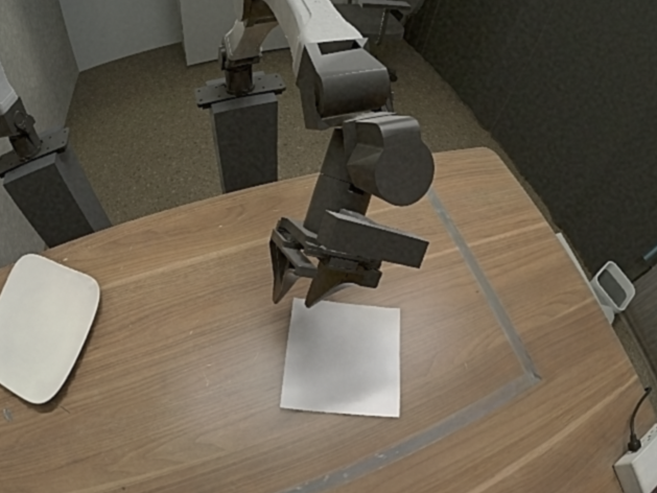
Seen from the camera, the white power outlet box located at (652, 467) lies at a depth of 14.1 inches.
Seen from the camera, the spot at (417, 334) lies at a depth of 20.3 inches.
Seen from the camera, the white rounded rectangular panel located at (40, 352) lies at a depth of 17.4 inches.
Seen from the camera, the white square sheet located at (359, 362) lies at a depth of 19.1 inches.
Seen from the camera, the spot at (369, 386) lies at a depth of 18.4 inches.
